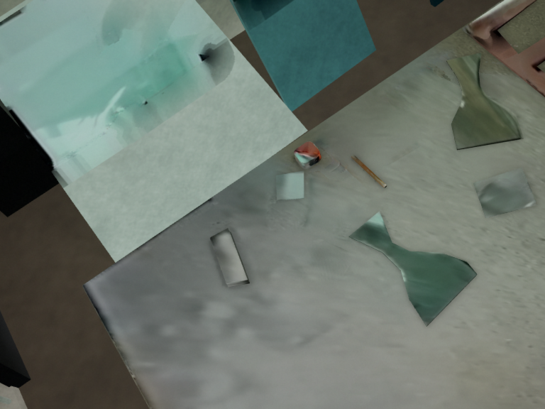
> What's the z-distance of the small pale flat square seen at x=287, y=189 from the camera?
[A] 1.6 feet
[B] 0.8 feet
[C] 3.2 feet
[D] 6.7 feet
[D] 6.7 feet
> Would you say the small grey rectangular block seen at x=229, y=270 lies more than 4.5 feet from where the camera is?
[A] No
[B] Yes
[B] Yes
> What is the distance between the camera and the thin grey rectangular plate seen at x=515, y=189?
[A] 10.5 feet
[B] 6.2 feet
[B] 6.2 feet
